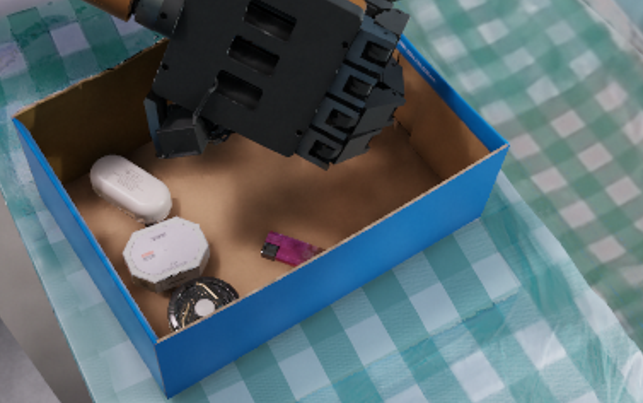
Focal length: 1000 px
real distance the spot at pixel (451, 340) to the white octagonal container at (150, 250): 25.6 cm
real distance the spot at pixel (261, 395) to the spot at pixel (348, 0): 30.7 cm
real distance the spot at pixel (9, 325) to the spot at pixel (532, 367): 99.5 cm
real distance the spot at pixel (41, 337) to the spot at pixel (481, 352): 92.7 cm
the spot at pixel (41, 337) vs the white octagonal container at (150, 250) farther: the spot at pixel (41, 337)
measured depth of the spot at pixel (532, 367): 79.8 cm
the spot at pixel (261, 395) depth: 77.7 cm
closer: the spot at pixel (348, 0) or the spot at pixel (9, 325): the spot at pixel (348, 0)
